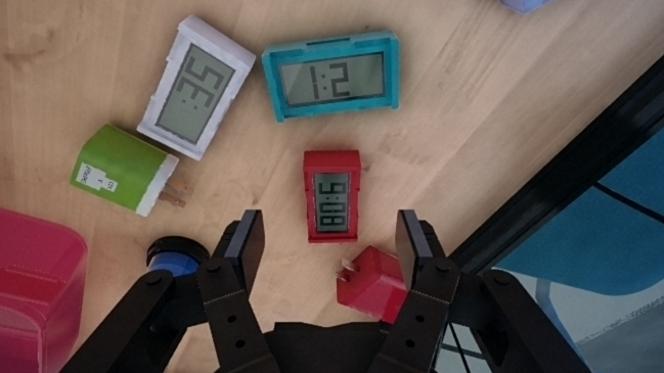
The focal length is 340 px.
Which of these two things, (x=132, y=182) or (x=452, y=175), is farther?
(x=452, y=175)

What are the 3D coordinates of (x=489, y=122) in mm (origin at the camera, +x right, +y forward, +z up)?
(91, 200, 37)

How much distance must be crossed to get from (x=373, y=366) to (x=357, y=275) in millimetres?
177

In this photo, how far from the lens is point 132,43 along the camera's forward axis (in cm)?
17.1

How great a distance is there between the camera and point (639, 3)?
16.4 cm

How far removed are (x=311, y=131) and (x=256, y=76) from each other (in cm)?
4.2

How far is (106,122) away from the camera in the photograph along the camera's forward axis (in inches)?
7.69

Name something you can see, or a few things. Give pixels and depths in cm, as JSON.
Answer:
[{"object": "teal digital timer", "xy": [329, 63], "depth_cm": 16.4}, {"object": "white digital timer", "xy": [213, 57], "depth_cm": 16.1}, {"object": "red digital timer", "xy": [324, 208], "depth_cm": 21.8}]

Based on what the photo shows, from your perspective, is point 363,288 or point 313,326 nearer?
point 313,326

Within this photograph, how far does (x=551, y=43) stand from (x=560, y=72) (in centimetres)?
1.8

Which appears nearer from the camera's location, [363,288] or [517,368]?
[517,368]

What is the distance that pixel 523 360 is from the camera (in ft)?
0.306

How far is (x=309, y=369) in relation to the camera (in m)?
0.087

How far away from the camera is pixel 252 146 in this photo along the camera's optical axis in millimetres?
207

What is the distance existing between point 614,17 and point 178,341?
0.239 metres

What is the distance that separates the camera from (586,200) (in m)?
0.557

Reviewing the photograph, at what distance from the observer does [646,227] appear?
0.594 meters

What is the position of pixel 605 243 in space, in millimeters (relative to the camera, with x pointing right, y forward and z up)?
(496, 619, -104)
